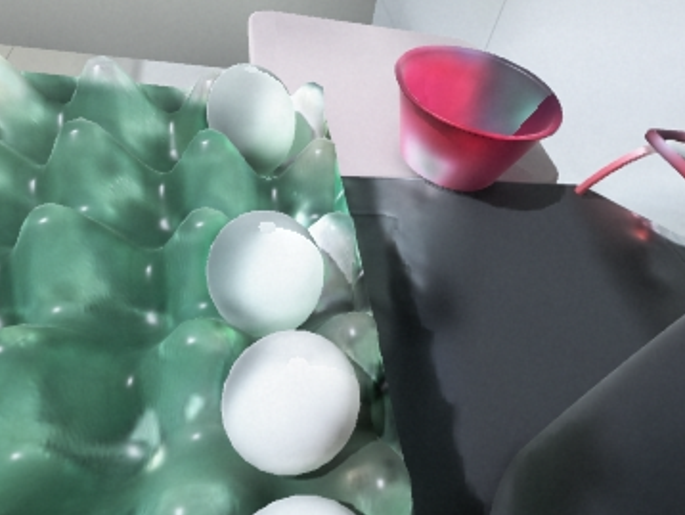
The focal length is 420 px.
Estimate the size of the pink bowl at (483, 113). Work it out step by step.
Actual span ≈ 12.7 cm
Edges: (400, 118), (562, 118)
Span in pixels = 562 − 400 = 162 px
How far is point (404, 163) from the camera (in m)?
0.380
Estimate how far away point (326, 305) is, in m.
0.175
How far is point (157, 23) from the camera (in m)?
1.565
